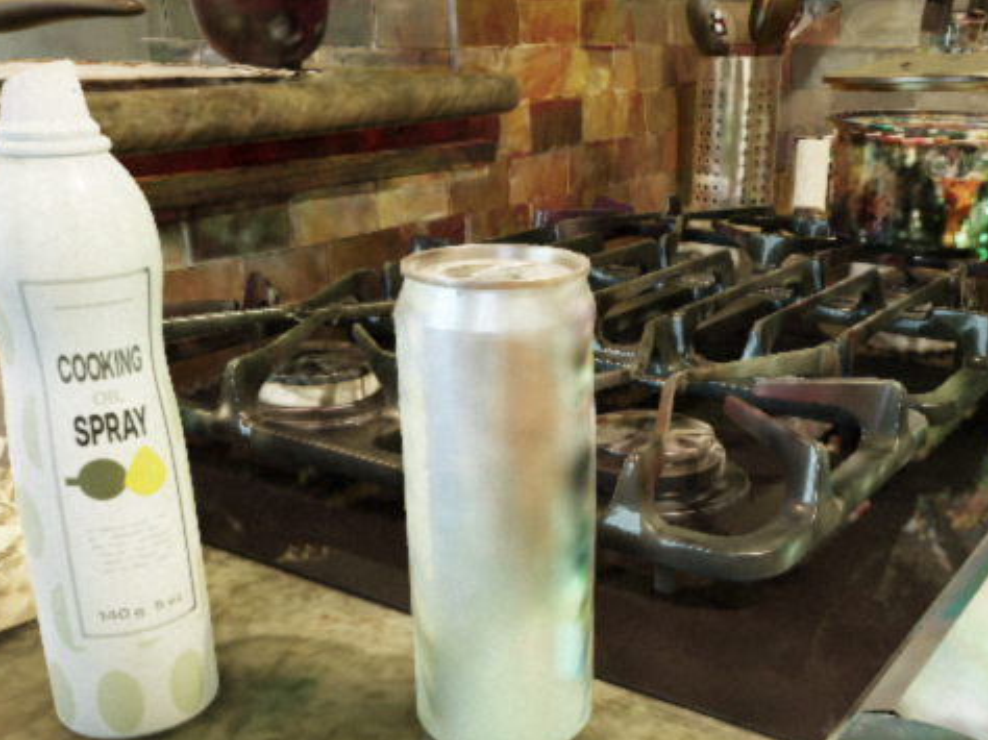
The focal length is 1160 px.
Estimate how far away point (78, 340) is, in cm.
32.9
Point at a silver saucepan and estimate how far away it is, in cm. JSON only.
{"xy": [922, 176], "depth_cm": 81.7}
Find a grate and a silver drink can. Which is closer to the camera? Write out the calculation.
Grate: pixel (886, 405), depth ≈ 55.9 cm
Silver drink can: pixel (484, 543), depth ≈ 33.2 cm
Depths: 33.2 < 55.9
Closer to the camera: silver drink can
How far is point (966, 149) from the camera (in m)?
0.800
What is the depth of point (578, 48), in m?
1.194
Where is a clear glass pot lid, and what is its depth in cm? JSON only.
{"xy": [976, 65], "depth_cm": 80.6}
